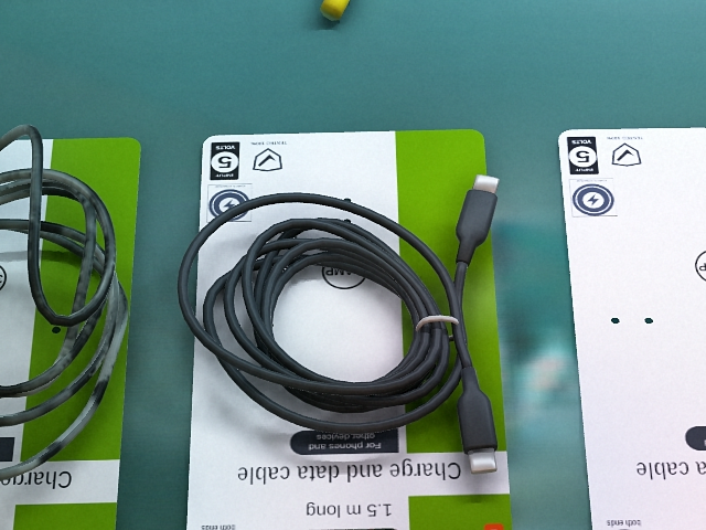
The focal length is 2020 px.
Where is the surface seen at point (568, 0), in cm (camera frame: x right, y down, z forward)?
(8.1, -10.0, 76.3)

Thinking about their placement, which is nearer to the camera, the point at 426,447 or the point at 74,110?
the point at 426,447

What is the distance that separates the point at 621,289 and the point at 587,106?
85 mm

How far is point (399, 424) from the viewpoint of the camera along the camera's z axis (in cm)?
63.2

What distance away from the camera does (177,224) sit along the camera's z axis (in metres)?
0.700

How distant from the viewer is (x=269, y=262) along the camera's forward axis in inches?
26.74

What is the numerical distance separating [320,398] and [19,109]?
0.571 ft

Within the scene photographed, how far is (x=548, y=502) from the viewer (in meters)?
0.628

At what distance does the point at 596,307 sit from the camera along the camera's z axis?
2.202ft

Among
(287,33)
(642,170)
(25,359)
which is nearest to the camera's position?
(25,359)

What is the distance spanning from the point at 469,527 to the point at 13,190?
0.189 metres

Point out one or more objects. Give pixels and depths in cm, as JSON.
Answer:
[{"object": "coiled dark grey cable", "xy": [478, 443], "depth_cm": 62.6}]

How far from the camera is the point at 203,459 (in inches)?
25.10

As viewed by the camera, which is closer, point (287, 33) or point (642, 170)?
point (642, 170)

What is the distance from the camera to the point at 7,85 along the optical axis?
74.2 cm

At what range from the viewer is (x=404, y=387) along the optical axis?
0.637 m

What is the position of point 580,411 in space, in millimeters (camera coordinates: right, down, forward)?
(73, 47, 649)

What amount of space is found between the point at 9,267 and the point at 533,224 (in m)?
0.180
